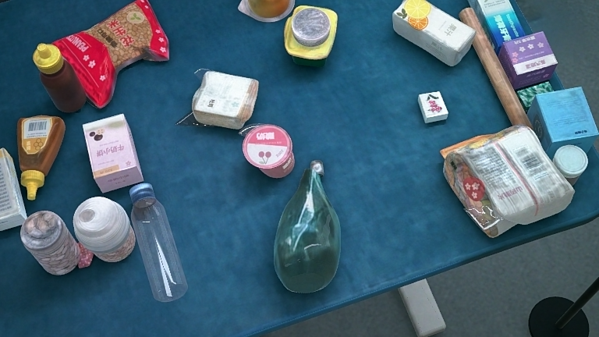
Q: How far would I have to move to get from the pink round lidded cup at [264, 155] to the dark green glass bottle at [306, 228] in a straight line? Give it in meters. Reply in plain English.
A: That's roughly 0.15 m.
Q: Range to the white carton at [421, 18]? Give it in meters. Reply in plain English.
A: The camera is 1.36 m from the white carton at [421, 18].
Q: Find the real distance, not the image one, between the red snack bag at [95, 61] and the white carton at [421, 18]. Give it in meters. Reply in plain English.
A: Close to 0.54 m.
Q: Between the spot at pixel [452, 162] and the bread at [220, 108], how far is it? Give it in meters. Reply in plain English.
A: ~0.37 m
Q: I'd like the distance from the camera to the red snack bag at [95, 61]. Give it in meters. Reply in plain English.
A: Maybe 1.37 m.
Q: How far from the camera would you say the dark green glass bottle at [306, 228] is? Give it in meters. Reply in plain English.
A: Close to 1.17 m.
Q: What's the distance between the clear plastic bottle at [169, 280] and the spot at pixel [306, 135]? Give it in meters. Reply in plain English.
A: Roughly 0.33 m in a straight line.
